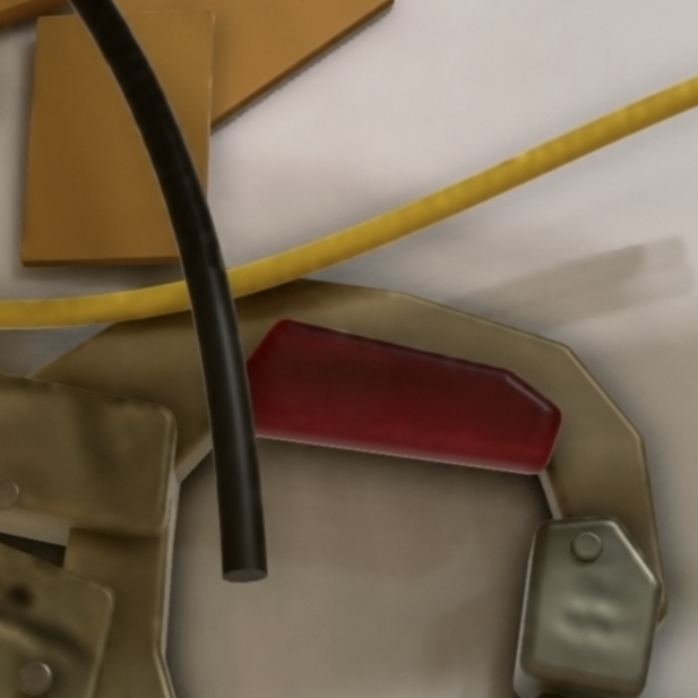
Checking: how far is the surface at (571, 683) from the surface at (43, 407)? Measure in cm. Tell me briefly.
Just about 11.1 cm.
Camera distance of the surface at (406, 151)? Measure in cm. Tell me briefly.
About 36.8 cm from the camera.
hey which is further back, the surface at (43, 407) or the surface at (405, 9)
Tell me briefly.
The surface at (405, 9).
